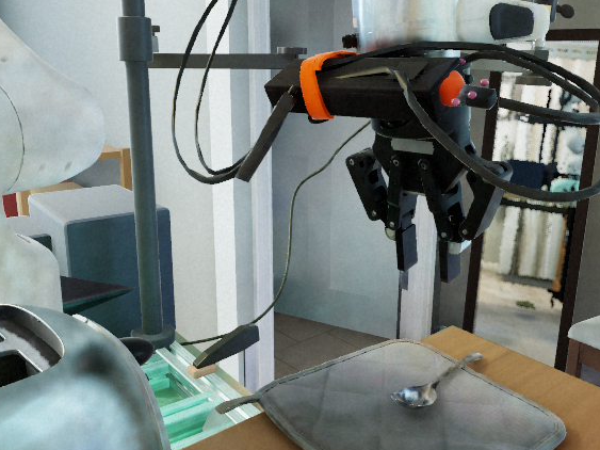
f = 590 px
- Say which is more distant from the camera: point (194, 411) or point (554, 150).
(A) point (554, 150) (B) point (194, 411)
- A
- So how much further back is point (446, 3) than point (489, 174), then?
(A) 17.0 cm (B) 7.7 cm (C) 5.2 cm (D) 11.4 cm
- B
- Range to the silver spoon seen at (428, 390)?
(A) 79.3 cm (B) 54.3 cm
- B
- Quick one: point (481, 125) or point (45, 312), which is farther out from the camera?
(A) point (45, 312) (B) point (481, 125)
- B
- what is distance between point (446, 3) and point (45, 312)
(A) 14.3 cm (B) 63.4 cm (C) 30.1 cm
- C
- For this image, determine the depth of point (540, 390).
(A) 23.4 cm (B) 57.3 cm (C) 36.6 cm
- B
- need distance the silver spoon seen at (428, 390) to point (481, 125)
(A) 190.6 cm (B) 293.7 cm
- A
